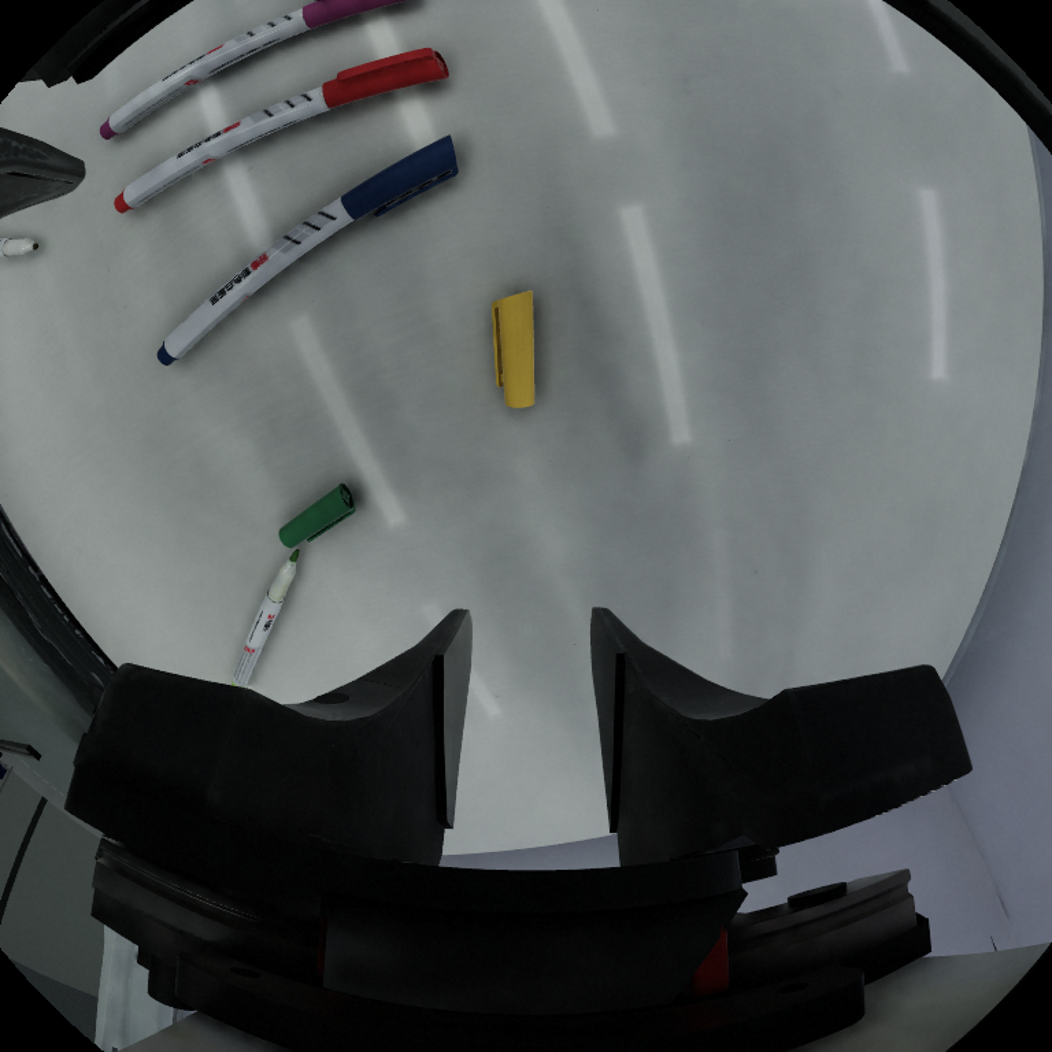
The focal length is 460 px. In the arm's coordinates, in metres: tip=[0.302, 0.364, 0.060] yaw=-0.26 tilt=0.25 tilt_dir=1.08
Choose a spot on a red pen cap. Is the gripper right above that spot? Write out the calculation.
Red pen cap: at (404, 71)
Where the gripper would land: (524, 500)
Error right in the picture ≈ -0.034 m
Error up in the picture ≈ 0.169 m
Picture right, in the arm's axes = (cos(yaw), sin(yaw)) = (cos(-0.26), sin(-0.26)) = (0.966, -0.257)
Picture up, in the arm's axes = (-sin(yaw), cos(yaw)) = (0.257, 0.966)
Move = error right × picture right + error up × picture up = -0.034 × (0.966, -0.257) + 0.169 × (0.257, 0.966) = (0.011, 0.172) m
Goal = tip + move = (0.302, 0.364) + (0.011, 0.172) = (0.313, 0.536) m
Length of the move = √(0.011² + 0.172²) = 0.172 m
Lined up (within 0.02 m)? 0.172 ≥ 0.02, so no
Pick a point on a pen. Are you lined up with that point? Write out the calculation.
Pen: at (296, 247)
Where the gripper would land: (524, 500)
Error right in the picture ≈ -0.075 m
Error up in the picture ≈ 0.111 m
Picture right, in the arm's axes = (cos(yaw), sin(yaw)) = (cos(-0.26), sin(-0.26)) = (0.966, -0.257)
Picture up, in the arm's axes = (-sin(yaw), cos(yaw)) = (0.257, 0.966)
Move = error right × picture right + error up × picture up = -0.075 × (0.966, -0.257) + 0.111 × (0.257, 0.966) = (-0.044, 0.127) m
Goal = tip + move = (0.302, 0.364) + (-0.044, 0.127) = (0.258, 0.491) m
Length of the move = √((-0.044)² + 0.127²) = 0.134 m
Lined up (within 0.02 m)? 0.134 ≥ 0.02, so no
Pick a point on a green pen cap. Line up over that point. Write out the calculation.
Green pen cap: at (337, 511)
Where the gripper would land: (524, 500)
Error right in the picture ≈ -0.077 m
Error up in the picture ≈ 0.006 m (measured in the arm's xy plane; from this camera angle, the point appears below the landing spot)
Picture right, in the arm's axes = (cos(yaw), sin(yaw)) = (cos(-0.26), sin(-0.26)) = (0.966, -0.257)
Picture up, in the arm's axes = (-sin(yaw), cos(yaw)) = (0.257, 0.966)
Move = error right × picture right + error up × picture up = -0.077 × (0.966, -0.257) + 0.006 × (0.257, 0.966) = (-0.073, 0.026) m
Goal = tip + move = (0.302, 0.364) + (-0.073, 0.026) = (0.229, 0.390) m
Length of the move = √((-0.073)² + 0.026²) = 0.077 m
Already lined up (within 0.02 m)? 0.077 ≥ 0.02, so no
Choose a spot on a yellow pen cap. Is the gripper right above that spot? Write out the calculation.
Yellow pen cap: at (504, 319)
Where the gripper would land: (524, 500)
Error right in the picture ≈ -0.005 m
Error up in the picture ≈ 0.076 m
Picture right, in the arm's axes = (cos(yaw), sin(yaw)) = (cos(-0.26), sin(-0.26)) = (0.966, -0.257)
Picture up, in the arm's axes = (-sin(yaw), cos(yaw)) = (0.257, 0.966)
Move = error right × picture right + error up × picture up = -0.005 × (0.966, -0.257) + 0.076 × (0.257, 0.966) = (0.015, 0.075) m
Goal = tip + move = (0.302, 0.364) + (0.015, 0.075) = (0.317, 0.439) m
Length of the move = √(0.015² + 0.075²) = 0.076 m
Lined up (within 0.02 m)? 0.076 ≥ 0.02, so no
